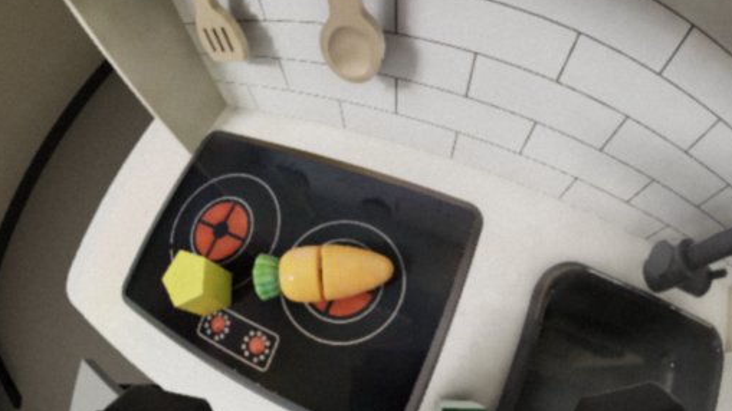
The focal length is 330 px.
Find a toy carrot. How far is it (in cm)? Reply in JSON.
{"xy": [358, 263], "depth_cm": 19.9}
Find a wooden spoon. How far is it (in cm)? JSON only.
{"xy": [358, 29], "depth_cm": 13.9}
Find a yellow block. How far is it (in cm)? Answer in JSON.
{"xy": [184, 282], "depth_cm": 18.8}
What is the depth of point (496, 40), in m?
0.143
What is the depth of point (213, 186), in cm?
25.8
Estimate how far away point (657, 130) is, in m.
0.137
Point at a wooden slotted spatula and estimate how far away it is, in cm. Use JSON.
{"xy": [227, 36], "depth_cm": 17.3}
